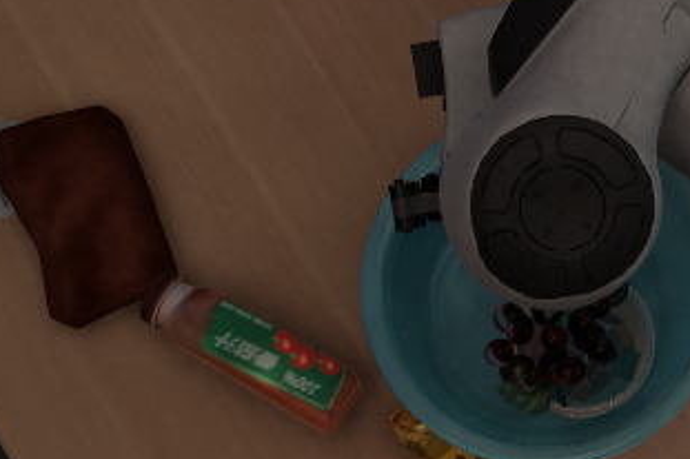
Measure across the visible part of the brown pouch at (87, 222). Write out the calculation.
Physical span ≈ 14.3 cm
Opposite edges: (46, 115), (121, 308)
Span in pixels = sqrt((121 - 46)^2 + (308 - 115)^2) = 207 px
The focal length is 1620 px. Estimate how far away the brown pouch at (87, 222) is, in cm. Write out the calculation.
Depth = focal length * physical span / span in pixels = 1620 * 14.3 / 207 = 111.9 cm
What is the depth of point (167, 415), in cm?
105.6
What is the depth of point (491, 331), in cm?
106.5
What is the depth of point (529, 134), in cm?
59.4
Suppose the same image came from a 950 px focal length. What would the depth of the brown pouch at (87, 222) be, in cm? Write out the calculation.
Depth = focal length * physical span / span in pixels = 950 * 14.3 / 207 = 65.6 cm
